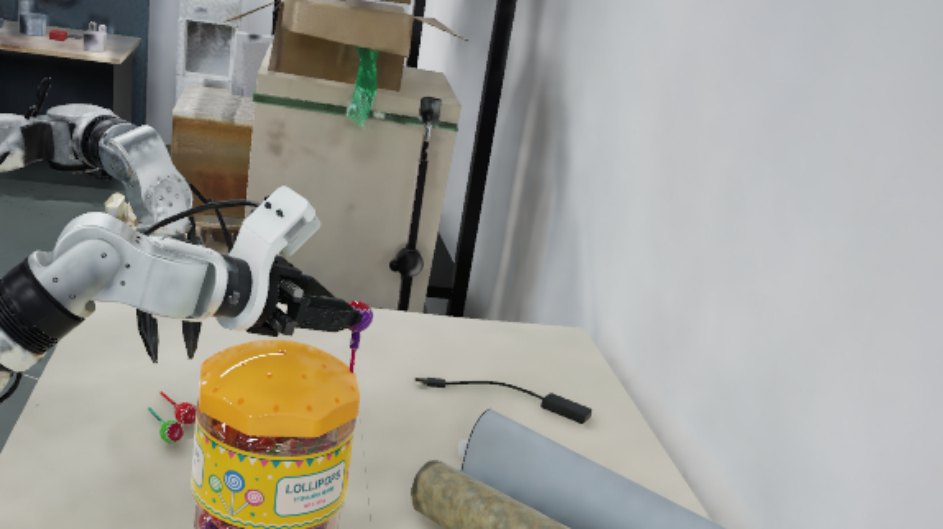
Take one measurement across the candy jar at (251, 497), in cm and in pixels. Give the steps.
True size: about 13.6 cm
Endpoints: (192, 491), (341, 508)
Size in pixels = sqrt((341 - 192)^2 + (508 - 491)^2) = 150 px
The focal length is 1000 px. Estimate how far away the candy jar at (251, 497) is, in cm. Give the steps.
Distance from the camera = focal length * true size / size in pixels = 1000 * 13.6 / 150 = 90.7 cm
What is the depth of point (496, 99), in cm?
226.8
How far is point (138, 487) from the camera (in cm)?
105.4
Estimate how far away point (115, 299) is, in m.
0.736
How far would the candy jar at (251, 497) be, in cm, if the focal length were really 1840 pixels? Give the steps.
Distance from the camera = focal length * true size / size in pixels = 1840 * 13.6 / 150 = 166.8 cm
